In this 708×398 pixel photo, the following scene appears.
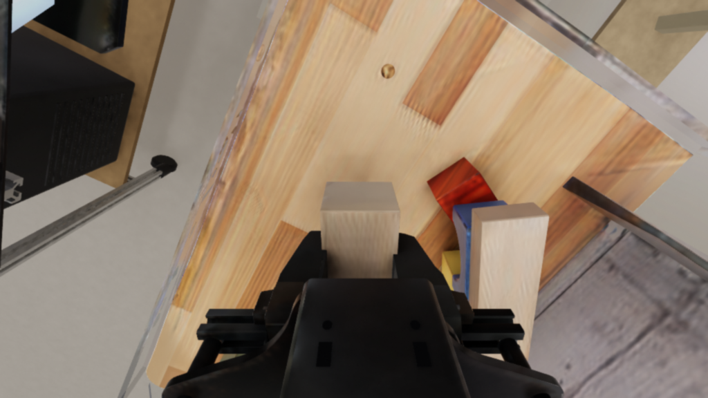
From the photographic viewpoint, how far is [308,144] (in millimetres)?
202

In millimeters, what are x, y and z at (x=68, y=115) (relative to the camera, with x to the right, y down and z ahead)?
(-388, -114, 430)

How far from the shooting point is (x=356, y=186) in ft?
0.436

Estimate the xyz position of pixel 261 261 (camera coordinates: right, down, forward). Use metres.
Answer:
(-0.070, 0.047, 0.240)

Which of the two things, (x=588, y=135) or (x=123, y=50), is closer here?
(x=588, y=135)

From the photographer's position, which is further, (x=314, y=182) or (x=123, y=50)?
(x=123, y=50)

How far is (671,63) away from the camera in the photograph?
25.49 inches

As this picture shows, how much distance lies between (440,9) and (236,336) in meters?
0.181

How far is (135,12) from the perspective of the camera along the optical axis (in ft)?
1.626

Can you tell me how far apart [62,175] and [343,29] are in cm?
52.6

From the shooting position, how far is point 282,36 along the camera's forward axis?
0.579 ft

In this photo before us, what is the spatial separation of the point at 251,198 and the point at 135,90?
483 mm

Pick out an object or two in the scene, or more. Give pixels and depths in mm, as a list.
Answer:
- red cube (458, 185): 180 mm

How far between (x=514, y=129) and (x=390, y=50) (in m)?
0.090

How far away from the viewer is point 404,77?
0.603 feet

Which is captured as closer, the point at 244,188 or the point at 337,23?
the point at 337,23

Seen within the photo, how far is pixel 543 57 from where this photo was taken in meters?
0.178

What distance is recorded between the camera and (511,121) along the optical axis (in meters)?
0.193
